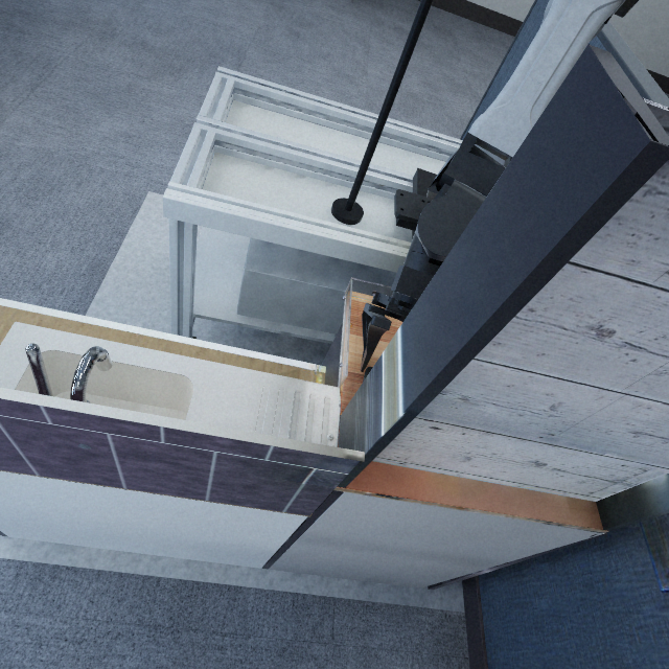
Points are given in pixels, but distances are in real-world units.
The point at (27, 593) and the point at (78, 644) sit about 5.1 in from each other.
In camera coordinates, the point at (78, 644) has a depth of 31.1 in.
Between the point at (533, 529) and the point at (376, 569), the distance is 15.1 in.
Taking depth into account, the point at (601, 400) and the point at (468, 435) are 4.8 in apart.
